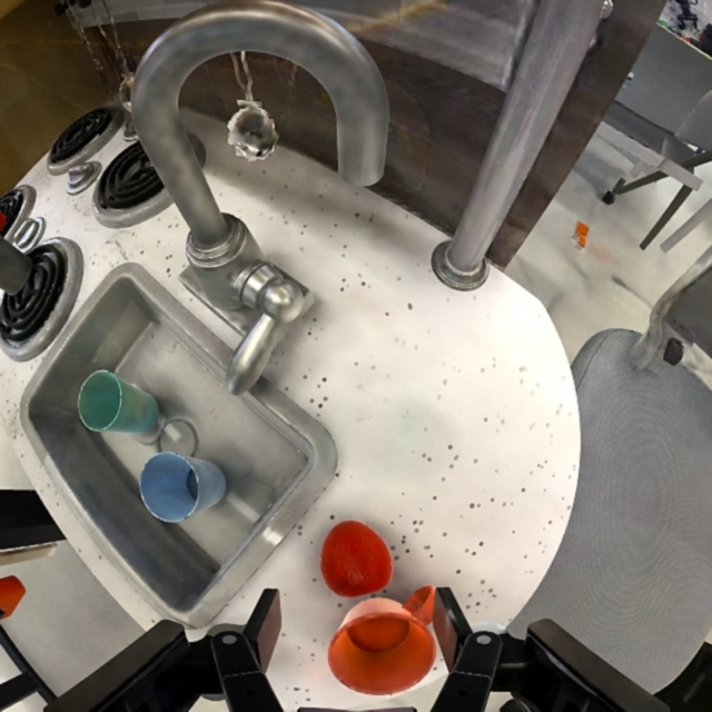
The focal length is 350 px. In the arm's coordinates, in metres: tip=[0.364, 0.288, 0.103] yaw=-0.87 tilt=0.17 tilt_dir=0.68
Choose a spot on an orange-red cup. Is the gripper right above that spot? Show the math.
Orange-red cup: at (405, 654)
Spot straight below the gripper: (356, 582)
Offset right in the image ≈ 0.029 m
Offset up in the image ≈ -0.061 m
Image right, in the arm's axes = (cos(yaw), sin(yaw)) = (cos(-0.87), sin(-0.87)) = (0.645, -0.764)
Image up, in the arm's axes = (-sin(yaw), cos(yaw)) = (0.764, 0.645)
Move = offset right × image right + offset up × image up = 0.029 × (0.645, -0.764) + (-0.061) × (0.764, 0.645) = (-0.028, -0.062) m
New position = tip + move = (0.364, 0.288) + (-0.028, -0.062) = (0.336, 0.226) m
Length of the move = √((-0.028)² + (-0.062)²) = 0.068 m
Lined up (within 0.02 m)? 0.068 ≥ 0.02, so no
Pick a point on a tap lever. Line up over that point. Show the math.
Tap lever: at (279, 297)
Spot straight below the gripper: (356, 582)
Offset right in the image ≈ -0.041 m
Offset up in the image ≈ 0.150 m
Image right, in the arm's axes = (cos(yaw), sin(yaw)) = (cos(-0.87), sin(-0.87)) = (0.645, -0.764)
Image up, in the arm's axes = (-sin(yaw), cos(yaw)) = (0.764, 0.645)
Move = offset right × image right + offset up × image up = -0.041 × (0.645, -0.764) + 0.150 × (0.764, 0.645) = (0.088, 0.128) m
New position = tip + move = (0.364, 0.288) + (0.088, 0.128) = (0.452, 0.416) m
Length of the move = √(0.088² + 0.128²) = 0.155 m
Lined up before the move (within 0.02 m)? 0.155 ≥ 0.02, so no
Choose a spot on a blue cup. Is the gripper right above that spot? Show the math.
Blue cup: at (191, 480)
Spot straight below the gripper: (356, 582)
Offset right in the image ≈ -0.141 m
Offset up in the image ≈ 0.043 m
Image right, in the arm's axes = (cos(yaw), sin(yaw)) = (cos(-0.87), sin(-0.87)) = (0.645, -0.764)
Image up, in the arm's axes = (-sin(yaw), cos(yaw)) = (0.764, 0.645)
Move = offset right × image right + offset up × image up = -0.141 × (0.645, -0.764) + 0.043 × (0.764, 0.645) = (-0.058, 0.135) m
New position = tip + move = (0.364, 0.288) + (-0.058, 0.135) = (0.306, 0.423) m
Length of the move = √((-0.058)² + 0.135²) = 0.147 m
Lined up (within 0.02 m)? 0.147 ≥ 0.02, so no
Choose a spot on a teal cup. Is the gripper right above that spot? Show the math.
Teal cup: at (114, 404)
Spot straight below the gripper: (356, 582)
Offset right in the image ≈ -0.217 m
Offset up in the image ≈ 0.102 m
Image right, in the arm's axes = (cos(yaw), sin(yaw)) = (cos(-0.87), sin(-0.87)) = (0.645, -0.764)
Image up, in the arm's axes = (-sin(yaw), cos(yaw)) = (0.764, 0.645)
Move = offset right × image right + offset up × image up = -0.217 × (0.645, -0.764) + 0.102 × (0.764, 0.645) = (-0.062, 0.232) m
New position = tip + move = (0.364, 0.288) + (-0.062, 0.232) = (0.302, 0.520) m
Length of the move = √((-0.062)² + 0.232²) = 0.240 m
Lined up (within 0.02 m)? 0.240 ≥ 0.02, so no
